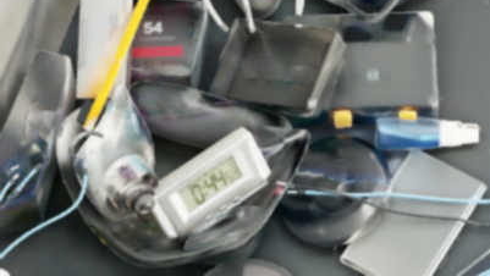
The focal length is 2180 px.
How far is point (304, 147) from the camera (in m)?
1.920
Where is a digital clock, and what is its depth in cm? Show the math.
Pixel: (202, 194)
Edge pixels: (156, 220), (260, 152)
Span in pixels = √((260 − 156)² + (220 − 152)²) = 124 px
Physical span ≈ 10.8 cm
Distance from the camera = focal length × physical span ÷ span in pixels = 2180 × 10.8 ÷ 124 = 189.9 cm
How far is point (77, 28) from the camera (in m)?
2.039
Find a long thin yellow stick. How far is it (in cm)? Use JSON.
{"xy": [109, 82], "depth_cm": 191.8}
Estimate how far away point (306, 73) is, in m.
1.955
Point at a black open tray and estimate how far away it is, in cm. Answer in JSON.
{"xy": [287, 72], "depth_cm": 196.6}
